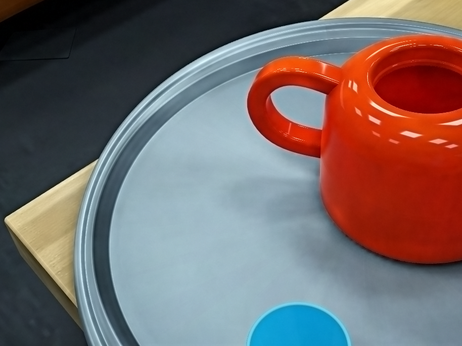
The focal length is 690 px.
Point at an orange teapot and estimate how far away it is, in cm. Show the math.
Location: (395, 186)
Edge pixels: (380, 41), (420, 263)
Size in pixels = sqrt((420 - 380)^2 + (263 - 41)^2) = 226 px
True size: about 11.5 cm
Distance from the camera = focal length * true size / size in pixels = 690 * 11.5 / 226 = 35.1 cm
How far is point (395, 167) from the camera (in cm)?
31.7
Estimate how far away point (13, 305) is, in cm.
127.0
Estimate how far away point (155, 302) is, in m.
0.36
